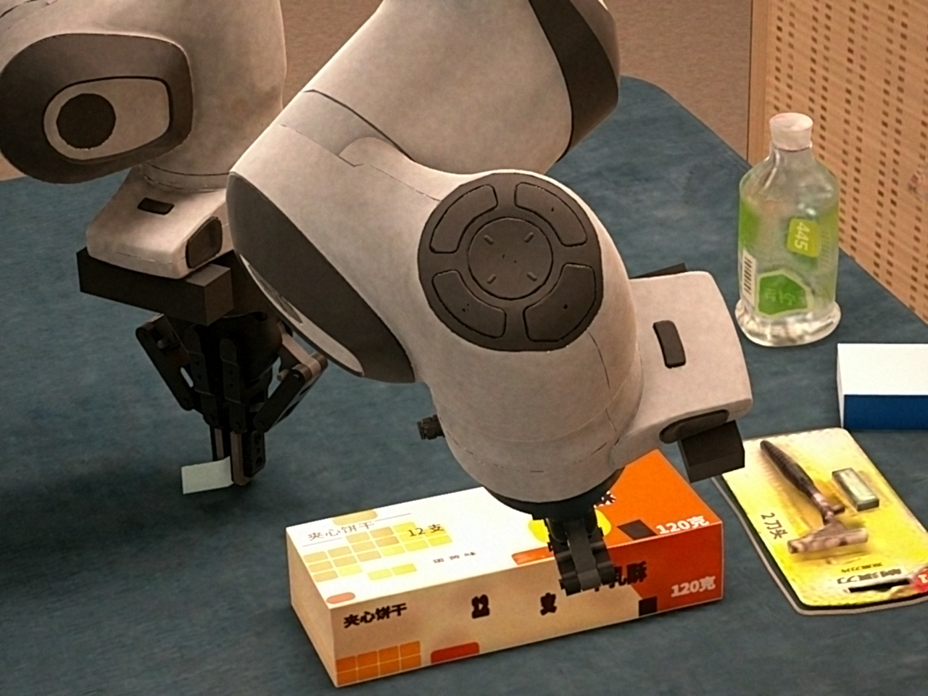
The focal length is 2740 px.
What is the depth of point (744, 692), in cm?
146.6
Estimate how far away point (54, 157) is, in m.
1.478
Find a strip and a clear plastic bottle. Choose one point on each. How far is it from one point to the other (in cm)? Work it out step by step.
Strip: pixel (212, 479), depth ≈ 166.1 cm
Clear plastic bottle: pixel (808, 216), depth ≈ 175.4 cm
Offset in the image plane ≈ 40.7 cm
Depth offset = 175.4 - 166.1 = 9.3 cm
Distance = √(offset in the image plane² + depth offset²) = √(40.7² + 9.3²) = 41.7 cm
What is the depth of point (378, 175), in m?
1.055
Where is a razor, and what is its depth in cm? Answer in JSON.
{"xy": [812, 499], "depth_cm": 160.0}
